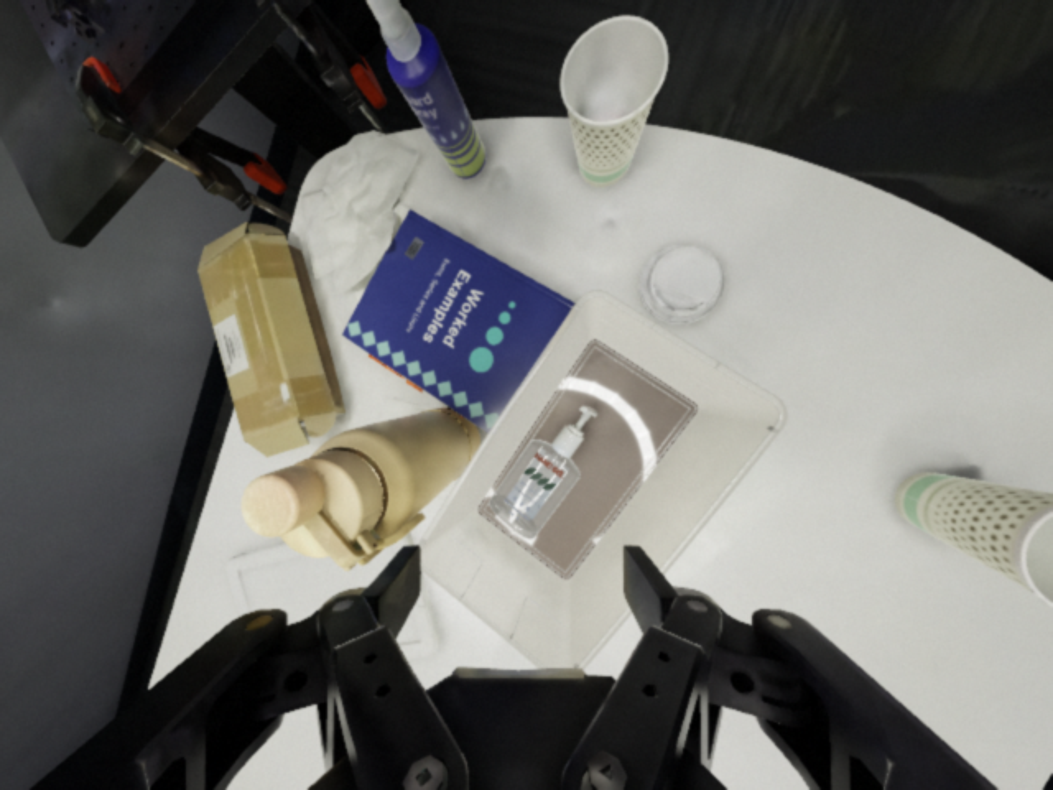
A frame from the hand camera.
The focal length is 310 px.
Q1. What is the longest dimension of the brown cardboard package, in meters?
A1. 0.305

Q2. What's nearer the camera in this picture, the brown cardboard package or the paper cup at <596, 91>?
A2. paper cup

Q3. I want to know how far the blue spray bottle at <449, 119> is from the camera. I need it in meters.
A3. 0.319

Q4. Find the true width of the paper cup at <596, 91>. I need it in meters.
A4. 0.083

